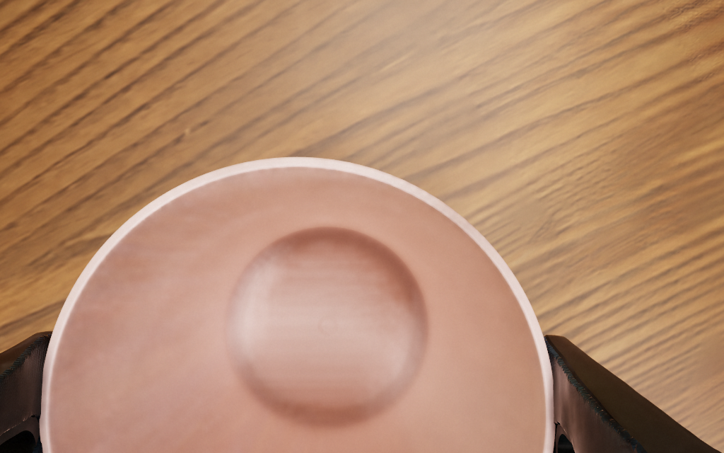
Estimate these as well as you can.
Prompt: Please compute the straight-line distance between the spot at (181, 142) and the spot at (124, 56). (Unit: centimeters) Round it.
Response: 3

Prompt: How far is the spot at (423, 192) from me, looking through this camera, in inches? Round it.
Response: 4

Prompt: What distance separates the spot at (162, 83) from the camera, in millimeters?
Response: 202

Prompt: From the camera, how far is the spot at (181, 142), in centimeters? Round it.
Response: 20

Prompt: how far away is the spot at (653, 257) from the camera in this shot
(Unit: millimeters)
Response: 202

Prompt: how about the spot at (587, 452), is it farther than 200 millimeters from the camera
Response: no

